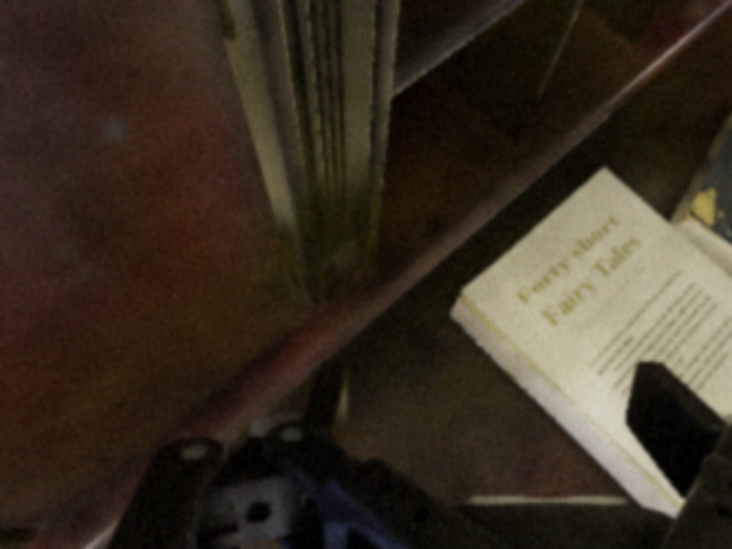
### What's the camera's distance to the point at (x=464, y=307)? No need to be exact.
Around 28 centimeters.

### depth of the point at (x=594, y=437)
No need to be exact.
Around 25 centimeters.

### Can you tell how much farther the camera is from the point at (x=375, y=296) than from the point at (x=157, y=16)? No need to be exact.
Around 18 centimeters.

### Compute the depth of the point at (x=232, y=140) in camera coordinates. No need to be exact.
Around 15 centimeters.

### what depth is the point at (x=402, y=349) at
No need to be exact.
Around 29 centimeters.

